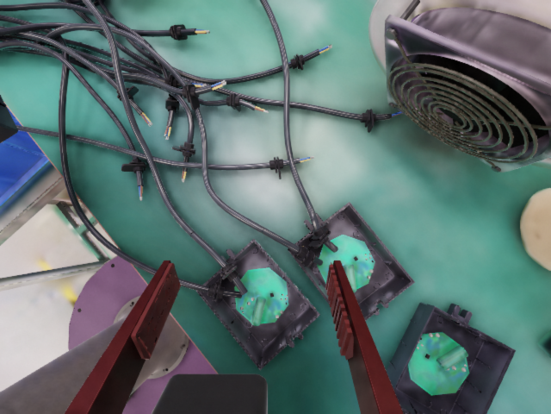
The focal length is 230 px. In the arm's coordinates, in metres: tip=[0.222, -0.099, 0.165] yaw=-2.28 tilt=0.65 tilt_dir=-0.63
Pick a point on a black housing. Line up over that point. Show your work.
Black housing: at (280, 306)
Where the gripper would land: (267, 256)
Gap right in the image ≈ 0.013 m
Gap up in the image ≈ -0.048 m
Image right, in the arm's axes = (cos(yaw), sin(yaw)) = (cos(-2.28), sin(-2.28)) = (-0.651, -0.759)
Image up, in the arm's axes = (-sin(yaw), cos(yaw)) = (0.759, -0.651)
Move = gap right * image right + gap up * image up = 0.013 * (-0.651, -0.759) + (-0.048) * (0.759, -0.651) = (-0.045, 0.021) m
New position = tip + move = (0.222, -0.099) + (-0.045, 0.021) = (0.177, -0.078) m
Distance to move = sqrt((-0.045)^2 + 0.021^2) = 0.050 m
Lined up before the move (within 0.02 m)? 0.050 >= 0.02, so no
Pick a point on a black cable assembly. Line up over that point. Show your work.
Black cable assembly: at (368, 119)
Where the gripper would land: (267, 256)
Gap right in the image ≈ 0.105 m
Gap up in the image ≈ 0.139 m
Image right, in the arm's axes = (cos(yaw), sin(yaw)) = (cos(-2.28), sin(-2.28)) = (-0.651, -0.759)
Image up, in the arm's axes = (-sin(yaw), cos(yaw)) = (0.759, -0.651)
Move = gap right * image right + gap up * image up = 0.105 * (-0.651, -0.759) + 0.139 * (0.759, -0.651) = (0.037, -0.170) m
New position = tip + move = (0.222, -0.099) + (0.037, -0.170) = (0.259, -0.269) m
Distance to move = sqrt(0.037^2 + (-0.170)^2) = 0.174 m
Lined up before the move (within 0.02 m)? 0.174 >= 0.02, so no
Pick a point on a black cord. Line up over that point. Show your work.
Black cord: at (100, 238)
Where the gripper would land: (267, 256)
Gap right in the image ≈ -0.174 m
Gap up in the image ≈ 0.018 m
Image right, in the arm's axes = (cos(yaw), sin(yaw)) = (cos(-2.28), sin(-2.28)) = (-0.651, -0.759)
Image up, in the arm's axes = (-sin(yaw), cos(yaw)) = (0.759, -0.651)
Move = gap right * image right + gap up * image up = -0.174 * (-0.651, -0.759) + 0.018 * (0.759, -0.651) = (0.127, 0.120) m
New position = tip + move = (0.222, -0.099) + (0.127, 0.120) = (0.349, 0.021) m
Distance to move = sqrt(0.127^2 + 0.120^2) = 0.175 m
Lined up before the move (within 0.02 m)? 0.175 >= 0.02, so no
